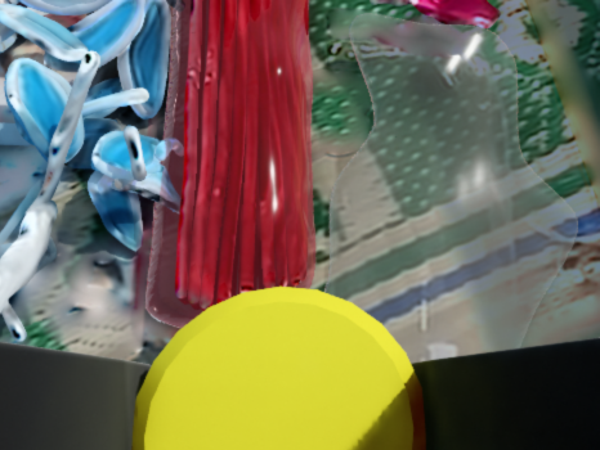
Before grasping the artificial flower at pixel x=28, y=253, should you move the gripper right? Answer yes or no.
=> No.
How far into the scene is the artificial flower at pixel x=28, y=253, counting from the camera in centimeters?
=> 31.5 cm.
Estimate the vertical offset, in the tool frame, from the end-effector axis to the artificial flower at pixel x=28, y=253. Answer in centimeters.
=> Down 2.1 cm.
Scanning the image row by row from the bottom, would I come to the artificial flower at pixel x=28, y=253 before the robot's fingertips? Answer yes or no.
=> No.
